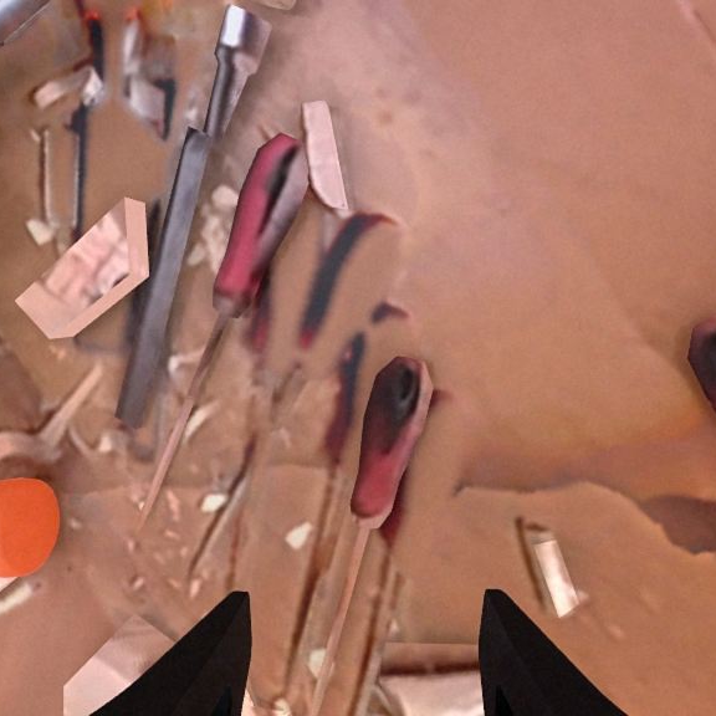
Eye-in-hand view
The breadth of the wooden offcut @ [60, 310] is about 0.022 m.
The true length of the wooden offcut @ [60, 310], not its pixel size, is 0.050 m.
